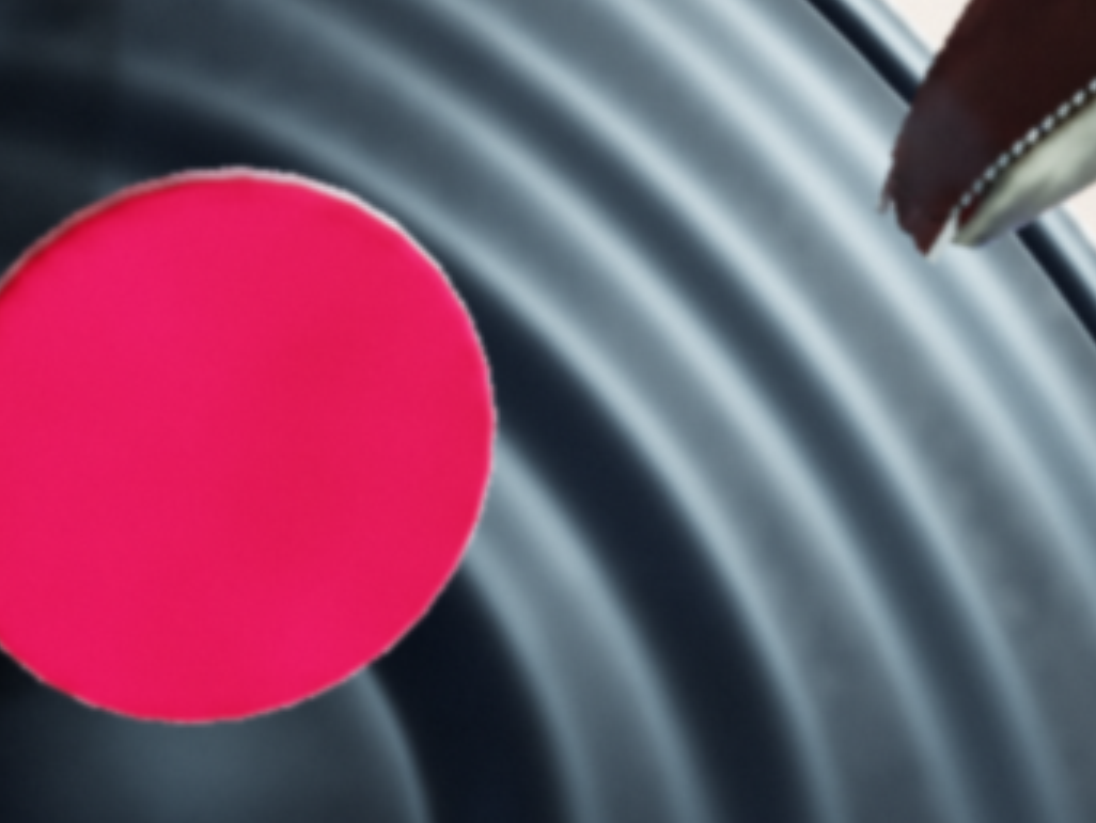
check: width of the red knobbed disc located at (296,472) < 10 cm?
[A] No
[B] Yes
B
